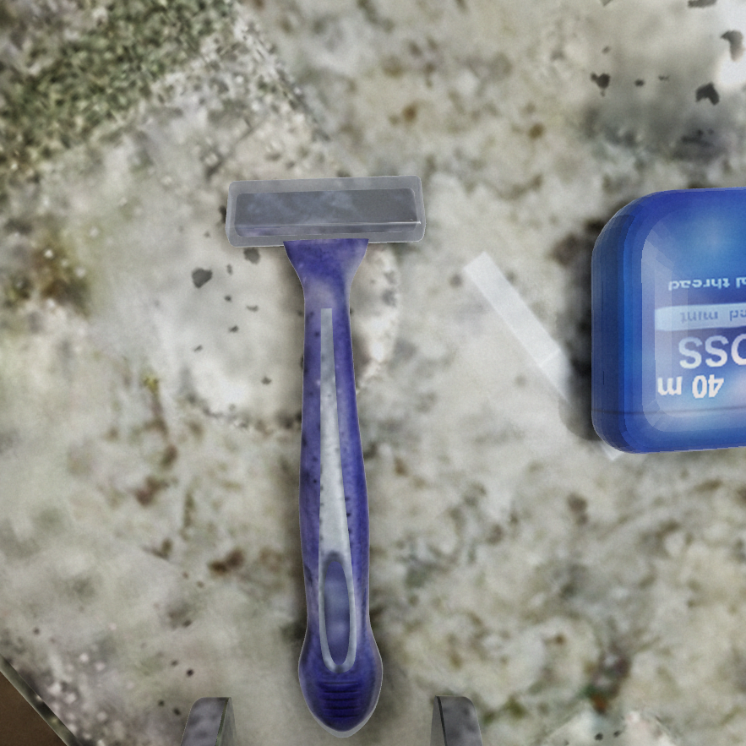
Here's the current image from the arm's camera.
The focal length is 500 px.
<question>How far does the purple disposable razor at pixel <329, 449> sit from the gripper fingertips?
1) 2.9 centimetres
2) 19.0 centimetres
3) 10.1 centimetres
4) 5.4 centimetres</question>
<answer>4</answer>
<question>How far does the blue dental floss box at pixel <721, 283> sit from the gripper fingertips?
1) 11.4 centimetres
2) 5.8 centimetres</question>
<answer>1</answer>
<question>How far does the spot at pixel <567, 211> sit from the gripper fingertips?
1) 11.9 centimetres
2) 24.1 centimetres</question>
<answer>1</answer>
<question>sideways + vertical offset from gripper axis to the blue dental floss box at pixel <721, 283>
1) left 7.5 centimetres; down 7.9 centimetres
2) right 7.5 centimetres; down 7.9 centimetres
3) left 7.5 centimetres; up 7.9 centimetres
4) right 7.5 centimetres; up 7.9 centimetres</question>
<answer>4</answer>
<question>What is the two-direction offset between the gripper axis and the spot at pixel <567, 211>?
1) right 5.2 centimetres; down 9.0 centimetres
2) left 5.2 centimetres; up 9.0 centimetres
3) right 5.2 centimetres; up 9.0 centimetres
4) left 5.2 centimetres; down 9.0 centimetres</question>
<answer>3</answer>
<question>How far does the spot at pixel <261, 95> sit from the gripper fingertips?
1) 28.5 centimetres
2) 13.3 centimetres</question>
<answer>2</answer>
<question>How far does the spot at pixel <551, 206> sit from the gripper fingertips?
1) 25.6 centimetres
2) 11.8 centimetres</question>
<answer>2</answer>
